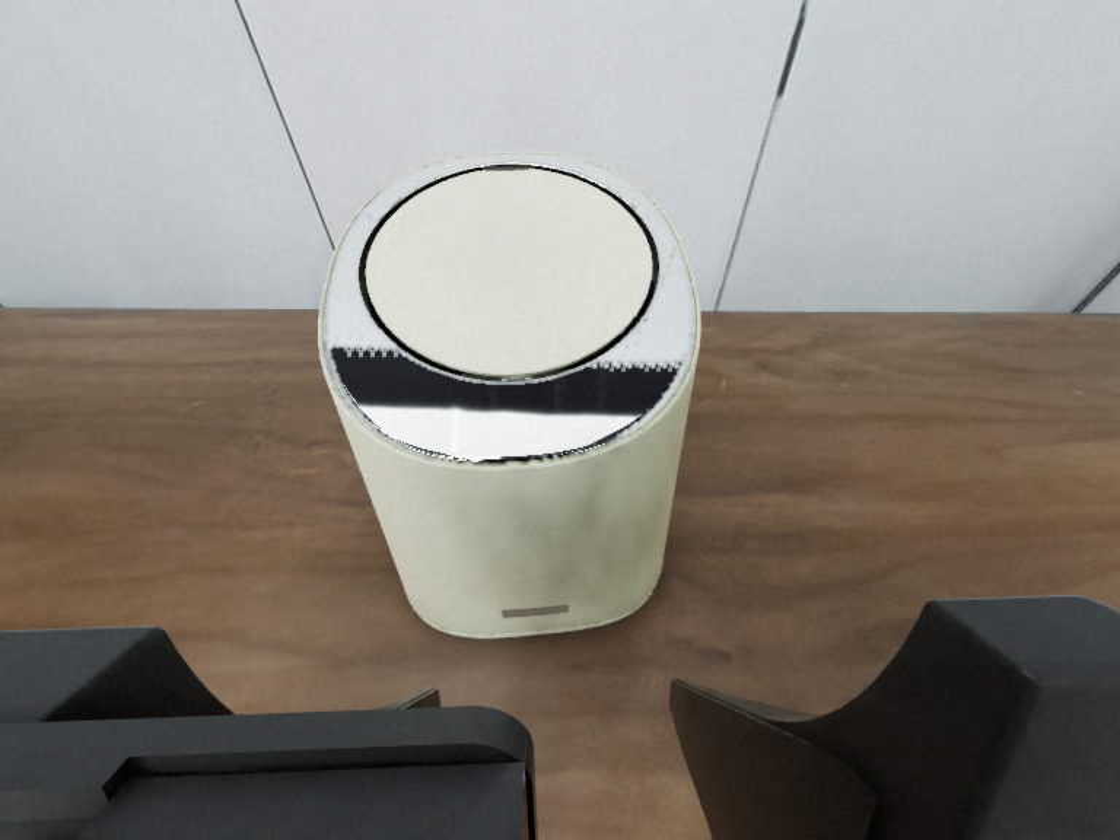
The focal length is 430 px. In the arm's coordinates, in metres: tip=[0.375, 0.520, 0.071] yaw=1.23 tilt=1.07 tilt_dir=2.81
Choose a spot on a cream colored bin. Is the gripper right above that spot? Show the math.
Cream colored bin: pixel (584, 508)
Going straight down, the gripper lands at: (556, 722)
Offset right in the picture ≈ 0.010 m
Offset up in the picture ≈ 0.040 m
Picture right, in the arm's axes = (cos(yaw), sin(yaw)) = (cos(1.23), sin(1.23)) = (0.334, 0.942)
Picture up, in the arm's axes = (-sin(yaw), cos(yaw)) = (-0.942, 0.334)
Move = offset right · picture right + offset up · picture up = 0.010 · (0.334, 0.942) + 0.040 · (-0.942, 0.334) = (-0.034, 0.023) m
Goal = tip + move = (0.375, 0.520) + (-0.034, 0.023) = (0.341, 0.543) m
Distance to move = √((-0.034)² + 0.023²) = 0.041 m
Lined up (within 0.02 m)? 0.041 ≥ 0.02, so no
